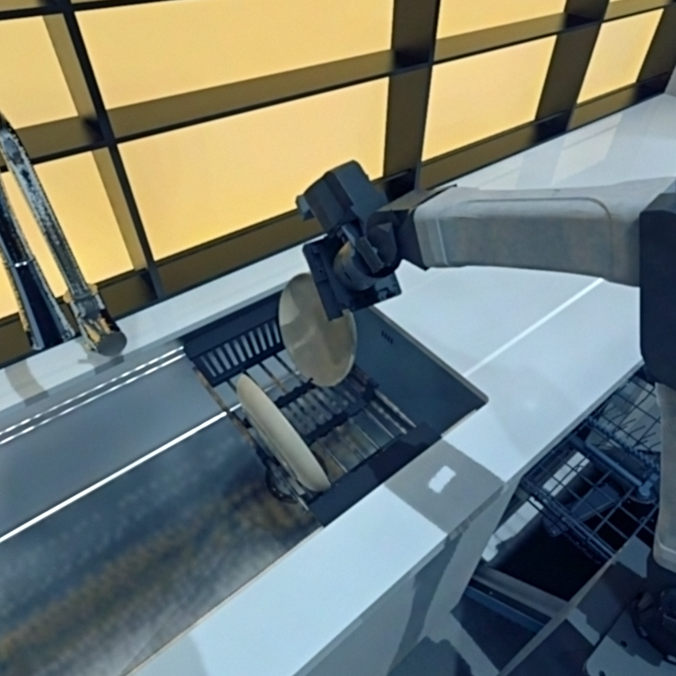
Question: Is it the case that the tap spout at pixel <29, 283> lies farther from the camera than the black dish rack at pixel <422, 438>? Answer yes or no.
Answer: no

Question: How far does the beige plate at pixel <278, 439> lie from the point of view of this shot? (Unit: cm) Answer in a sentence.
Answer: Relative to the camera, the beige plate at pixel <278, 439> sits at a depth of 59.3 cm.

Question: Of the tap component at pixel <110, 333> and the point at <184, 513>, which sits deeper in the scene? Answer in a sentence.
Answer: In this photo, of the tap component at pixel <110, 333> and the point at <184, 513>, the more distant one is the point at <184, 513>.

